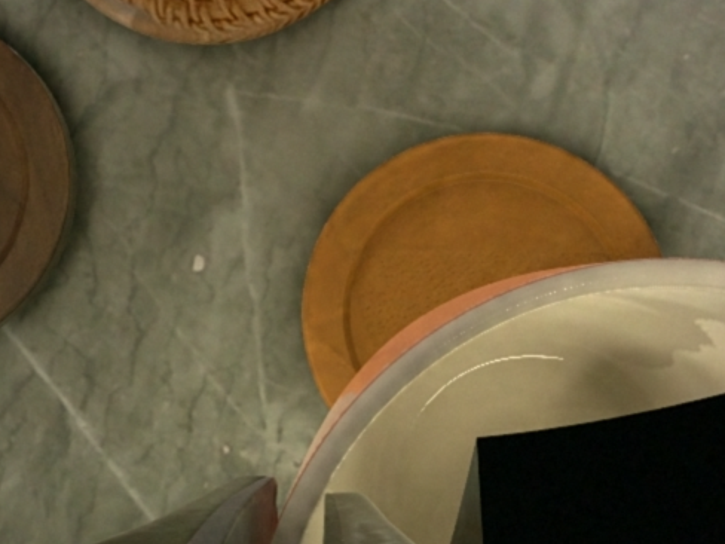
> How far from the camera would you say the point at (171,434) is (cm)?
25.2 centimeters
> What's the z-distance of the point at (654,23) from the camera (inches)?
10.1 inches
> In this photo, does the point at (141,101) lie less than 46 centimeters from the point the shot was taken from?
yep
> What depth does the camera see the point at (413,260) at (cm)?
24.6 centimeters
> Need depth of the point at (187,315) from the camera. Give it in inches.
10.0 inches
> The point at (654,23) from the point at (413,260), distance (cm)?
8.9 centimeters
